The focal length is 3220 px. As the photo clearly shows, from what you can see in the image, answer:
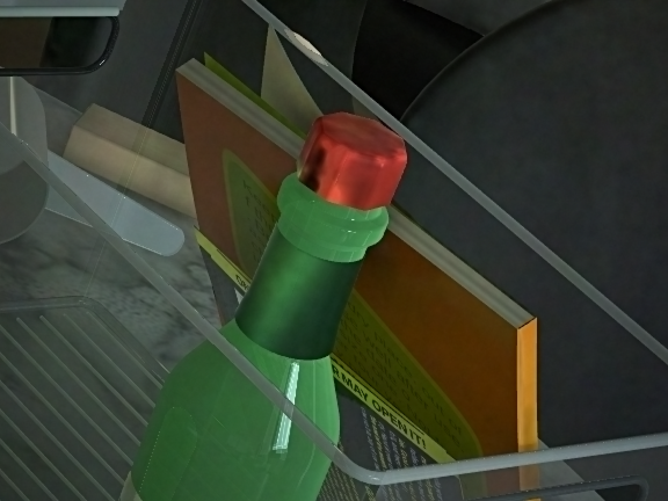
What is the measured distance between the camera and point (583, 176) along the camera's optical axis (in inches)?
55.45

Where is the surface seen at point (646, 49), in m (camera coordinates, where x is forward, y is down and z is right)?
(1.397, -0.087, 0.135)

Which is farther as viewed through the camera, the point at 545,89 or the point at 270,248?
the point at 545,89

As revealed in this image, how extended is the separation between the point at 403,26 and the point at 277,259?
1367 mm

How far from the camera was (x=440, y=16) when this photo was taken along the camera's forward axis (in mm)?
2226

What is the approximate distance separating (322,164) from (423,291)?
0.150 feet

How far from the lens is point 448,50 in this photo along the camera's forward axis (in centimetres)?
216.7

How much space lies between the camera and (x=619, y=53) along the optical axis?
4.574ft

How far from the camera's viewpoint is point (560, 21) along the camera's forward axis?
138.3cm

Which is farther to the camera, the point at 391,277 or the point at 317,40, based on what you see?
the point at 317,40

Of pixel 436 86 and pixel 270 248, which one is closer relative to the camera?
pixel 270 248

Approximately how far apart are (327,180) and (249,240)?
90 mm

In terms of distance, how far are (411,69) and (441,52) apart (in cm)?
5.4

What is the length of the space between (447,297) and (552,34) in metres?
0.59

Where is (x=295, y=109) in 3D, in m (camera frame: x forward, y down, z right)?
(0.856, -0.037, -0.010)

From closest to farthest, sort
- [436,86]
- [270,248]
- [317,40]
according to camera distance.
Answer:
[270,248]
[436,86]
[317,40]

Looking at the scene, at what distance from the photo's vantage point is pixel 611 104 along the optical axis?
140.0 cm

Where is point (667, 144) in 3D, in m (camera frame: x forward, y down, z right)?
(1.413, -0.046, 0.146)

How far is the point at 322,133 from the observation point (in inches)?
31.04

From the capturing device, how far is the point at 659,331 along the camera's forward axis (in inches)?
56.89

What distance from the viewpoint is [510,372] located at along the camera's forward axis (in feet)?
2.61

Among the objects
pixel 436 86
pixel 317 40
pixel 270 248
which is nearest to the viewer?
pixel 270 248
